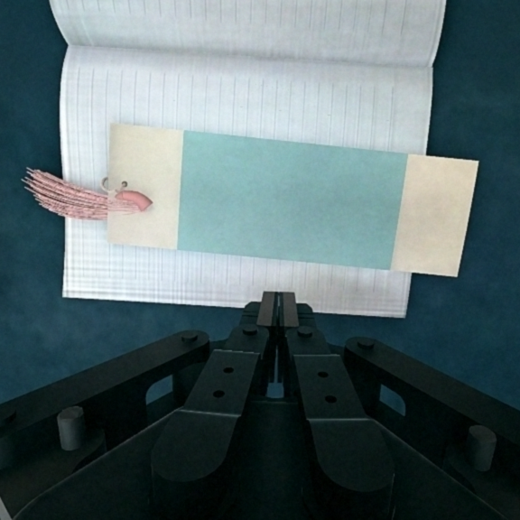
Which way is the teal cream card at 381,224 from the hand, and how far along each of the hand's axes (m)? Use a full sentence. You'd move 0.060 meters to the right, 0.029 meters up and 0.073 meters forward.
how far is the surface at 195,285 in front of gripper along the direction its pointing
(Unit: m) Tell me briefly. Roughly 0.067 meters.
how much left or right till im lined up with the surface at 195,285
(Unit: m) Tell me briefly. Best guess: 0.052 meters to the left.
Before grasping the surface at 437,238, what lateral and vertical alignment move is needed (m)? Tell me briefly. That's 0.094 meters to the right and 0.020 meters up.
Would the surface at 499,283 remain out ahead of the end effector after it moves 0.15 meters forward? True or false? False
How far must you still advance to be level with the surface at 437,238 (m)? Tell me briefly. 0.073 meters forward.
